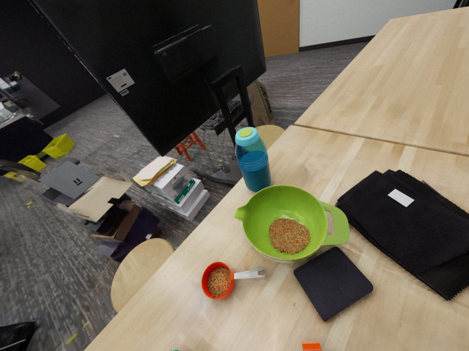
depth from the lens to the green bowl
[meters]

0.459 m

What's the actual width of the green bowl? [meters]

0.209 m

